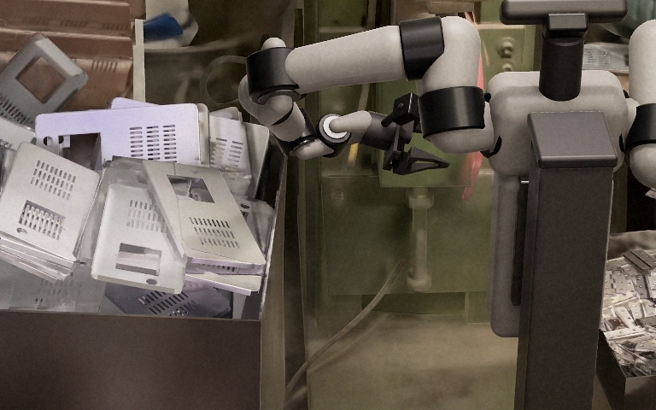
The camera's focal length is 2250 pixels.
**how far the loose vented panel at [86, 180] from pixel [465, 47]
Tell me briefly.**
~0.8 m

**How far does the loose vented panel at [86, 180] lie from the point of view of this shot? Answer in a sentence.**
The camera is 3.7 m from the loose vented panel at [86, 180].

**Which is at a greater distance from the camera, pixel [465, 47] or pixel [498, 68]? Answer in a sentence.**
It's pixel [498, 68].

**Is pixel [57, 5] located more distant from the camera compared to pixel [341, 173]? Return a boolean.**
false

